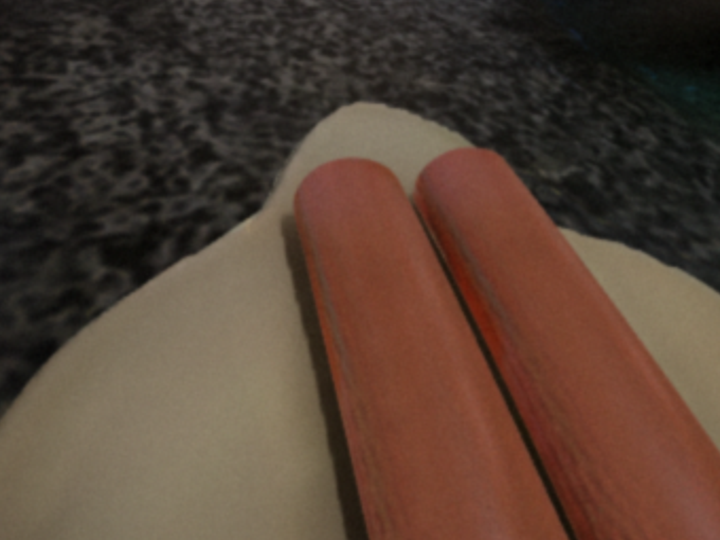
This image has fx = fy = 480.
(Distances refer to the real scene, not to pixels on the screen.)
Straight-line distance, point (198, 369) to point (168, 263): 3.2cm.
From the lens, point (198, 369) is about 8.8cm away.
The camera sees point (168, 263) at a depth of 11.0cm.
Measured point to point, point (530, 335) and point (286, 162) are 8.7cm apart.
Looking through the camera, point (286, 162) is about 13.6cm away.
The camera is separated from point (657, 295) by 10.4cm.
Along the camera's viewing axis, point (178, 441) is 7.9cm out.
